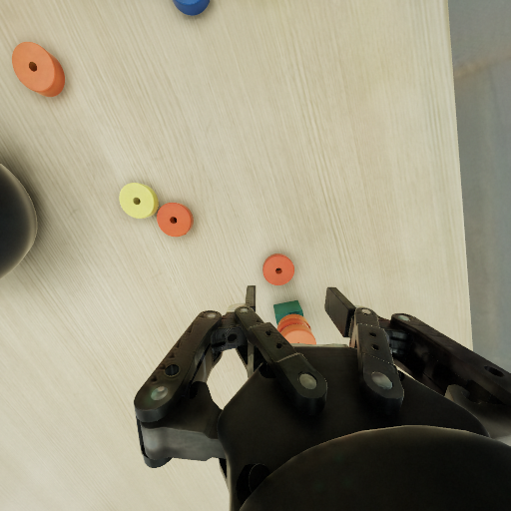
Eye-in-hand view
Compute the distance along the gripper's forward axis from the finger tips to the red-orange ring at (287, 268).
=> 57 mm.
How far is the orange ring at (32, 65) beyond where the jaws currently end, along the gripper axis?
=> 63 mm.
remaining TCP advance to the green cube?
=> 53 mm.
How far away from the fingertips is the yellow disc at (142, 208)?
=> 172 mm.
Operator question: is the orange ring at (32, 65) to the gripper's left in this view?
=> Yes.
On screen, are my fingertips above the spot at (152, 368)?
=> Yes.
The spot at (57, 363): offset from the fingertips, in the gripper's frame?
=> 296 mm left; 135 mm down; 68 mm forward.
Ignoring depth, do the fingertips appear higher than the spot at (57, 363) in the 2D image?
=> Yes.
